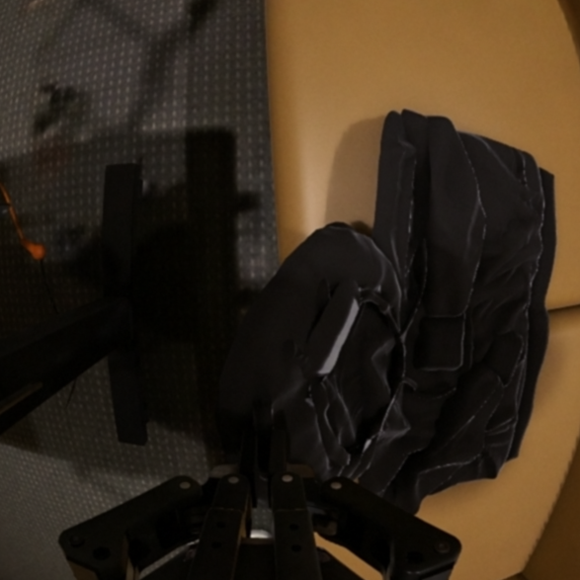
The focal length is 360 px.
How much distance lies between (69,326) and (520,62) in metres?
0.727

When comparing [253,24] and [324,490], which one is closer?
[324,490]

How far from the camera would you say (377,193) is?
0.913ft

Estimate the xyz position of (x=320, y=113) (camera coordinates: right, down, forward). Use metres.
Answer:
(0.032, -0.177, 0.330)

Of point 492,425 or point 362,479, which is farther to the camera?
point 492,425

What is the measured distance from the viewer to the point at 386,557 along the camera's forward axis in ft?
0.333

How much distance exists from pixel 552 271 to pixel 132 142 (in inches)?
34.48

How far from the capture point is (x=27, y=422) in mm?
883

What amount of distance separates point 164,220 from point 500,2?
782 mm

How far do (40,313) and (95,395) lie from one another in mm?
276

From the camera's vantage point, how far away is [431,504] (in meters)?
0.406

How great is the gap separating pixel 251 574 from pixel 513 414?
1.339ft

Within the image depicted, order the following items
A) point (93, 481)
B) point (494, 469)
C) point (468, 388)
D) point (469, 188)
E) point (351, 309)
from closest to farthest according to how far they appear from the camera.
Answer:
1. point (351, 309)
2. point (469, 188)
3. point (468, 388)
4. point (494, 469)
5. point (93, 481)

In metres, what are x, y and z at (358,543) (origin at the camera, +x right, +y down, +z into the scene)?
(0.027, 0.098, 0.113)

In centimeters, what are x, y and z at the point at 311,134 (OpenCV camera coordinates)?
(2.3, -15.5, 33.5)

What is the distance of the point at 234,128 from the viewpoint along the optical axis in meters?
0.754

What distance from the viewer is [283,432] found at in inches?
6.52

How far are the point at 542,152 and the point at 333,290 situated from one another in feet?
1.155

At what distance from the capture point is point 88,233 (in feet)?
2.587

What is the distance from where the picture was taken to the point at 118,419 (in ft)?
2.450

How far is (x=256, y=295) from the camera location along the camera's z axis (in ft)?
2.688

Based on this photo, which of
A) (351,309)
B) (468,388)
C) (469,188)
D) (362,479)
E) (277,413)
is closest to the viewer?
(277,413)

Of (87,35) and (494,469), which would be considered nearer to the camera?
(494,469)
